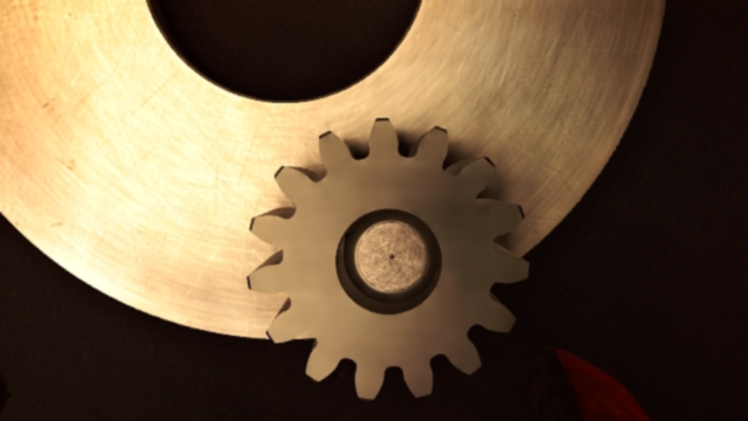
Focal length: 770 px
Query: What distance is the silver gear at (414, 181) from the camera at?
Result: Around 11.3 centimetres.
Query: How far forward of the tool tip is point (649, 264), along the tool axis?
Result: Around 5.4 centimetres.
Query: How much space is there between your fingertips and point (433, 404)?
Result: Around 6.5 centimetres.
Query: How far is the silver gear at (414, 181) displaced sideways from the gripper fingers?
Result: 1.7 centimetres to the right.
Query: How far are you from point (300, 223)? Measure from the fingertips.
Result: Around 3.0 centimetres.
